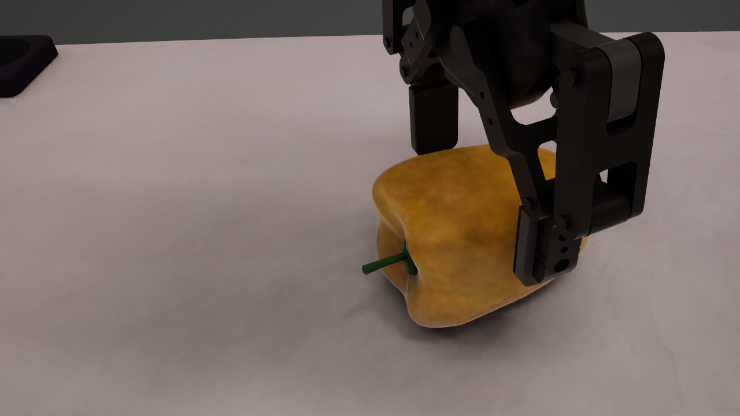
Query: How much distance separates the camera from the spot at (173,93)?
A: 792 millimeters
B: 468 millimeters
C: 2267 millimeters
D: 1340 millimeters
Result: B: 468 millimeters
Query: Pick the farther one: the spot at (445,219) or the spot at (33,314).
A: the spot at (445,219)
B: the spot at (33,314)
Result: B: the spot at (33,314)
Query: Which has the lower depth value, the spot at (529,147) or the spot at (700,36)?
A: the spot at (529,147)
B: the spot at (700,36)
Result: A: the spot at (529,147)
Query: For this image, determine the depth of the spot at (84,80).
A: 495 millimeters
B: 923 millimeters
C: 1724 millimeters
D: 265 millimeters
Result: A: 495 millimeters
Query: Depth of the spot at (229,345) from the viewer?
A: 295 millimeters
B: 147 millimeters
C: 592 millimeters
Result: A: 295 millimeters
